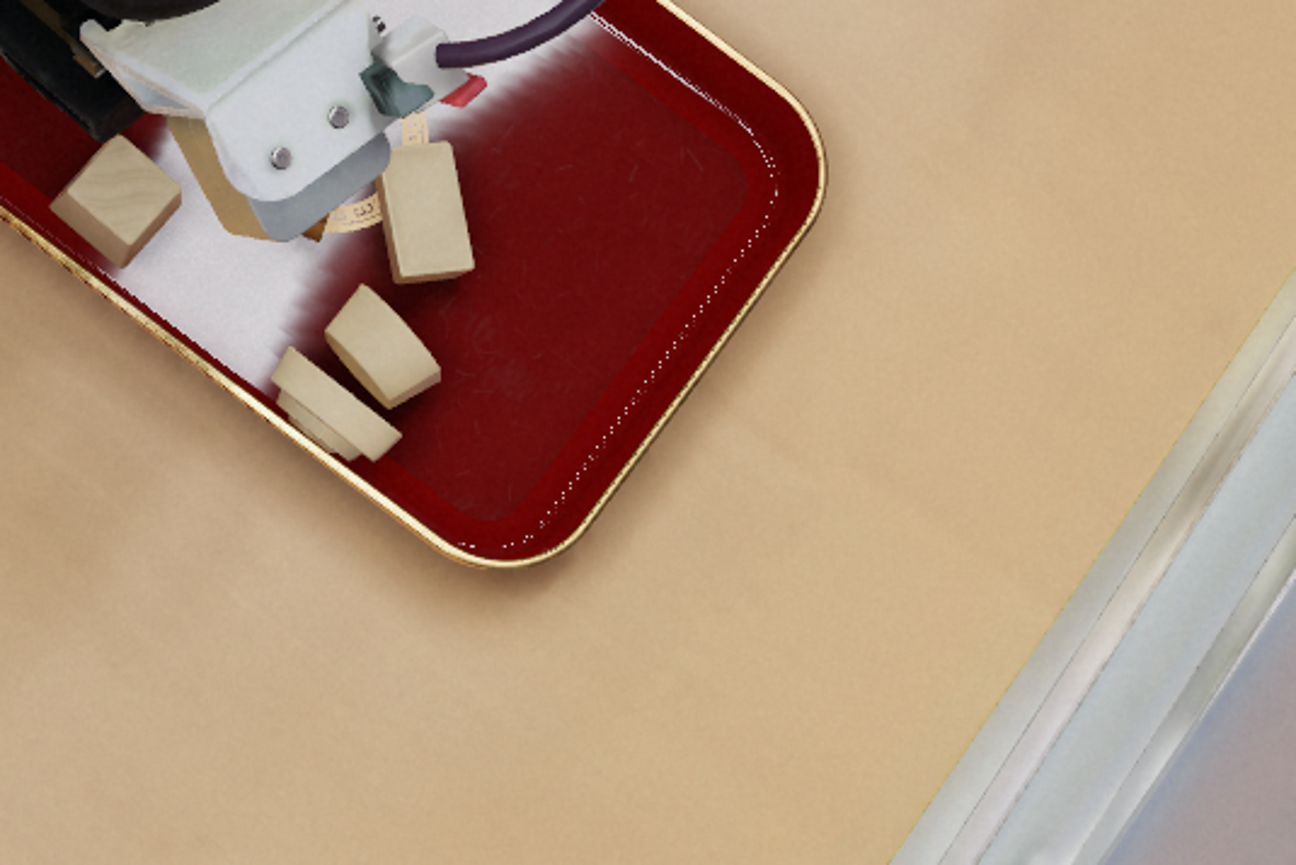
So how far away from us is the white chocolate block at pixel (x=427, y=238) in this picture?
5.7 feet.
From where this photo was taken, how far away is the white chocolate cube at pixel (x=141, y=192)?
5.7 feet.
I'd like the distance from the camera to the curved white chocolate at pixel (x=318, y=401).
5.6 feet.
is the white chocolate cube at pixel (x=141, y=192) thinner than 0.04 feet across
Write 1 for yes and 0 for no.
0
